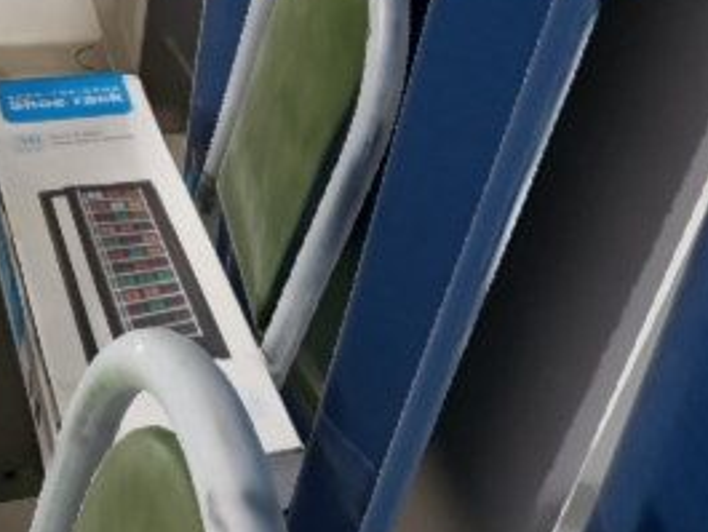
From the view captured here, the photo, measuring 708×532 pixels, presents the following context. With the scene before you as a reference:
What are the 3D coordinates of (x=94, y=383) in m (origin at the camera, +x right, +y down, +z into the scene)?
(-0.139, 0.063, 0.661)

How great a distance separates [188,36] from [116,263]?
498mm

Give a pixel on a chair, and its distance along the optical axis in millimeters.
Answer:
(343, 113), 988 millimeters

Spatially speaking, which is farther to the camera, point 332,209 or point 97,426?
point 332,209

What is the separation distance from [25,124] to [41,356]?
0.346 m

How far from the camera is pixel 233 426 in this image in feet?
1.736

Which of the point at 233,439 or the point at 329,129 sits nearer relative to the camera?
the point at 233,439

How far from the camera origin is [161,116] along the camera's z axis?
164.4 cm

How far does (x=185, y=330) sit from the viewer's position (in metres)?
1.121

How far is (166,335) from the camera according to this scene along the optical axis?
600 mm

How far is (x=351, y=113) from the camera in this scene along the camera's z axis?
984 mm

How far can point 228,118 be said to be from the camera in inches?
50.13

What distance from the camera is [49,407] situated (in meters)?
1.028

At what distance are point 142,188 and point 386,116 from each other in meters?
0.403

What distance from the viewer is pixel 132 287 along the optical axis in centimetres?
114.8

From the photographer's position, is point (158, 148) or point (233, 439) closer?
point (233, 439)

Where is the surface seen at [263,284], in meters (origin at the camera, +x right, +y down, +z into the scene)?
(-0.083, 0.017, 1.124)

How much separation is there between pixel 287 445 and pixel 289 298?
12.3cm
